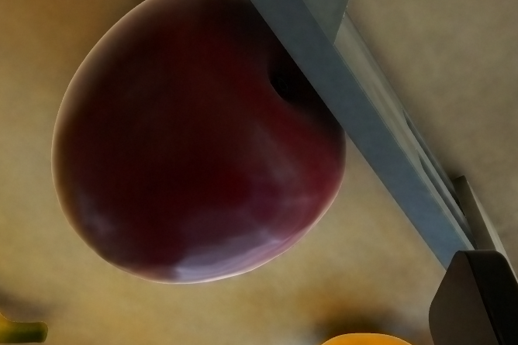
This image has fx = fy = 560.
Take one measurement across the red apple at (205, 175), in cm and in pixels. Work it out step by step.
Actual size ≈ 6.7 cm
Edges: (104, 35), (268, 262)
Size in pixels = sqrt((268 - 104)^2 + (262 - 35)^2) = 280 px
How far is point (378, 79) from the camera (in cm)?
15.7
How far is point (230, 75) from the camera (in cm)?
12.0
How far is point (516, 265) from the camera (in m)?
0.239
